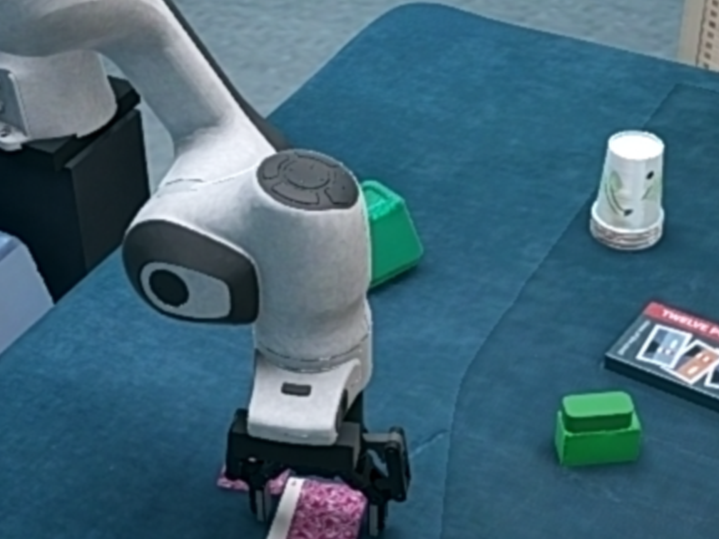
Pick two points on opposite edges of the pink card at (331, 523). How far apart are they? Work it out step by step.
Actual size ≈ 5.7 cm
Endpoints: (292, 514), (358, 530)
Size in the image = √((358 - 292)² + (530 - 514)²) = 68 px
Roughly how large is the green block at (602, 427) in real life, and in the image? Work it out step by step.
Actual size ≈ 7.0 cm
Endpoints: (556, 432), (640, 424)
Size in the image = √((640 - 556)² + (432 - 424)²) = 84 px
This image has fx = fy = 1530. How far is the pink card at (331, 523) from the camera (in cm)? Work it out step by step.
Depth = focal length × actual size / size in the image = 1530 × 5.7 / 68 = 128.2 cm
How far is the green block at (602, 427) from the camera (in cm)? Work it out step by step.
Depth = focal length × actual size / size in the image = 1530 × 7.0 / 84 = 127.5 cm
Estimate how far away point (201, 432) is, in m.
1.357
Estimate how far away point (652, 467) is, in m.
1.300
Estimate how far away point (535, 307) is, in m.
1.478
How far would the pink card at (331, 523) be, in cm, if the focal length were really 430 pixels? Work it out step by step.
Depth = focal length × actual size / size in the image = 430 × 5.7 / 68 = 36.0 cm
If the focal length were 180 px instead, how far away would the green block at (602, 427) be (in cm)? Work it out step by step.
Depth = focal length × actual size / size in the image = 180 × 7.0 / 84 = 15.0 cm
